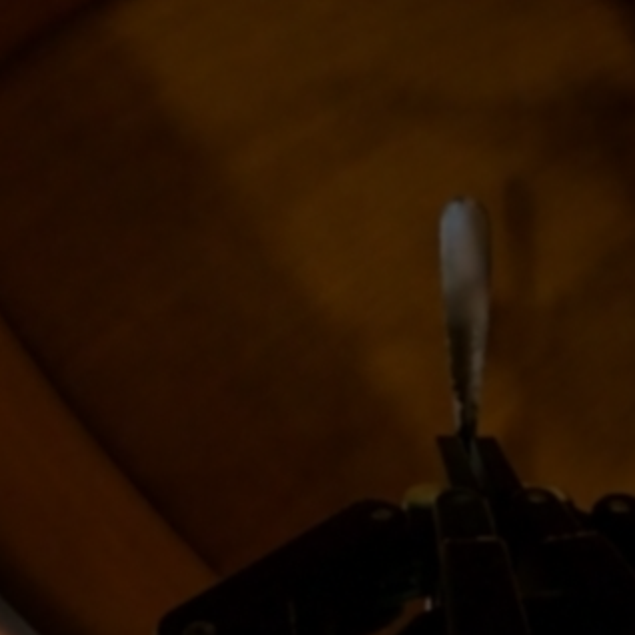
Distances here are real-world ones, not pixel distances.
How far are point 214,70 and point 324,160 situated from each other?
0.064 metres

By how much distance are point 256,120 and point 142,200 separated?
59 millimetres

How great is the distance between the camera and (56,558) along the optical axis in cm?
12.6

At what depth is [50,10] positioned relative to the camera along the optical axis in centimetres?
20.5

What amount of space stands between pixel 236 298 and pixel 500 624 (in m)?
0.185

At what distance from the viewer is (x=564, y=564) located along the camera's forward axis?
84 millimetres

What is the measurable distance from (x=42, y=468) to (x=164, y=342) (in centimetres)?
8.3

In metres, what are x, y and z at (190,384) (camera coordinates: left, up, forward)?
(0.053, -0.027, 0.233)

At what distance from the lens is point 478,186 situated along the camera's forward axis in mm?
259

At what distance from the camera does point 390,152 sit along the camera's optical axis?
0.250 m

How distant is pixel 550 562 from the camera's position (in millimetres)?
90

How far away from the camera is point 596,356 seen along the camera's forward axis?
27.3 centimetres

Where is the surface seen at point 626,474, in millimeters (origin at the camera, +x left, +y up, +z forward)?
(-175, -86, 279)

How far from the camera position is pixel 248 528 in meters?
0.237

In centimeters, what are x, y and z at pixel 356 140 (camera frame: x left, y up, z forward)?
(-1.6, 8.0, 24.7)

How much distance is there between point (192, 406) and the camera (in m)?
0.233

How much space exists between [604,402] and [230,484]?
198mm
